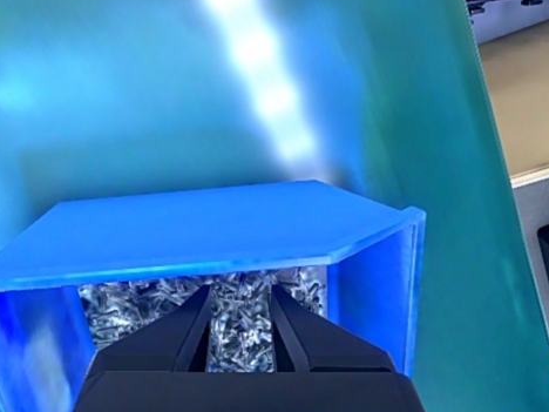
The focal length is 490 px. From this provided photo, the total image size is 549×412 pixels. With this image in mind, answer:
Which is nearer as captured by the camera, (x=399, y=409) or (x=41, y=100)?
(x=399, y=409)

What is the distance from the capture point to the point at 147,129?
17.8 cm

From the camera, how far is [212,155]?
0.604 feet

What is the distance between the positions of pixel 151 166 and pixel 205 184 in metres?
0.021

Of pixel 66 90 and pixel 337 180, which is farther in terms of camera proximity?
pixel 337 180

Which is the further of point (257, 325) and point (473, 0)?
point (473, 0)

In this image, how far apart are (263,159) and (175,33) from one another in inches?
2.09

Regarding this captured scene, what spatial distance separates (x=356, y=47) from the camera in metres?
0.172

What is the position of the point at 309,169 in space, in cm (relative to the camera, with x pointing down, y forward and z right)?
(-1.4, 18.9, 1.3)

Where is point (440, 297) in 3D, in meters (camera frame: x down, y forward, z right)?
(0.040, 0.217, 0.072)

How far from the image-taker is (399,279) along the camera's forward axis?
0.163 metres

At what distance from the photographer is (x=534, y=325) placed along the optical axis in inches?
8.94

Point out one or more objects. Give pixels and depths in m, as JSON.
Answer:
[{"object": "small blue bin", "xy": [272, 229], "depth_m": 0.146}]

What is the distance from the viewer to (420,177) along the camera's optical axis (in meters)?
0.193

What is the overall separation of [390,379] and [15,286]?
95 millimetres

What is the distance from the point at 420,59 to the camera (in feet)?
0.575

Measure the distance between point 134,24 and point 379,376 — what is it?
132 millimetres

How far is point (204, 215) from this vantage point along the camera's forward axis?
6.36 inches
